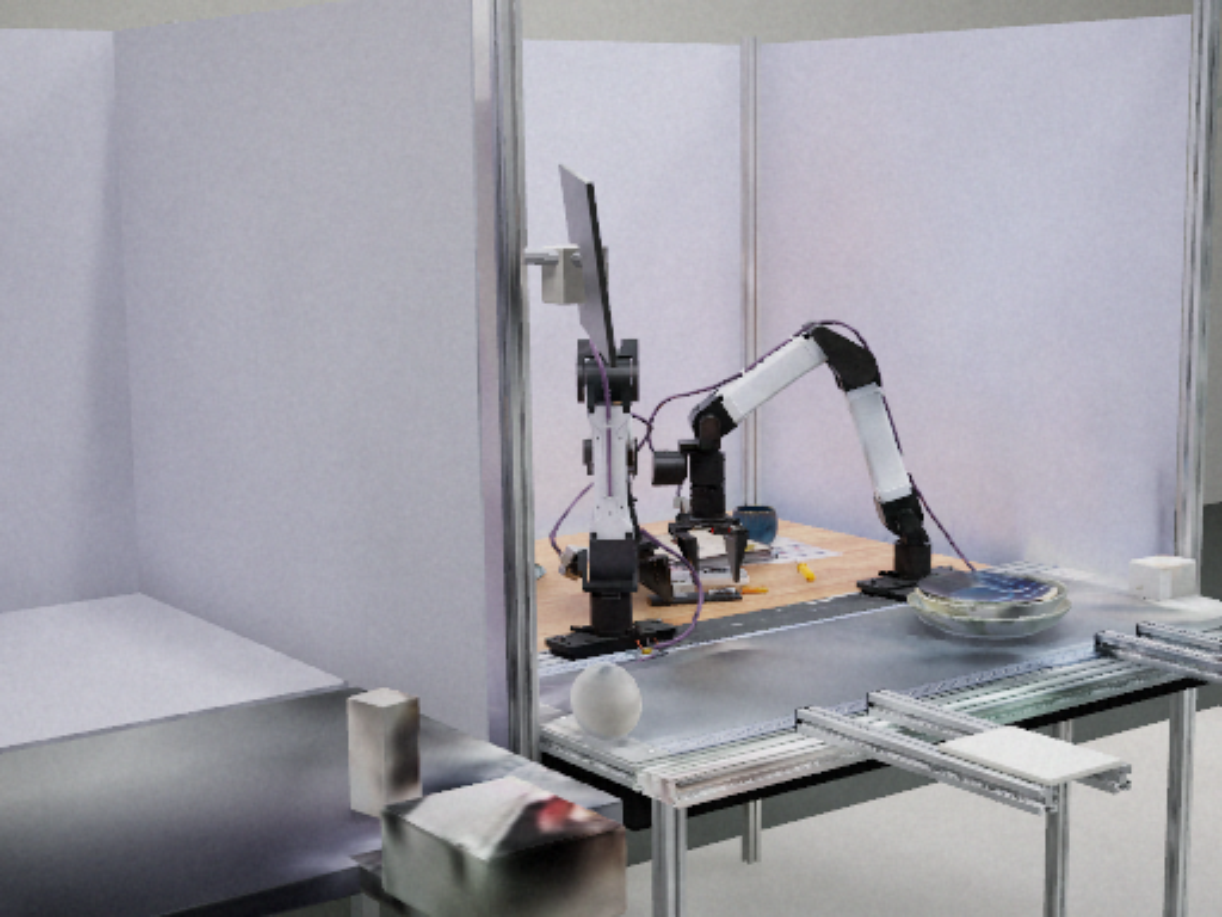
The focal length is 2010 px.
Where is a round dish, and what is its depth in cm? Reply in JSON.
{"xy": [1025, 612], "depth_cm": 293.6}
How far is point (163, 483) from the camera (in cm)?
324.1
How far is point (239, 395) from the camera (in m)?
2.980
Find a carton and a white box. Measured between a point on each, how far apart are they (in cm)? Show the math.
Carton: at (387, 743), depth ≈ 220.4 cm
White box: at (1158, 579), depth ≈ 318.6 cm
Offset in the image plane ≈ 111.8 cm
Depth offset = 318.6 - 220.4 = 98.2 cm
Straight-line distance = √(offset in the image plane² + depth offset²) = √(111.8² + 98.2²) = 148.8 cm
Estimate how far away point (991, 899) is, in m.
4.005
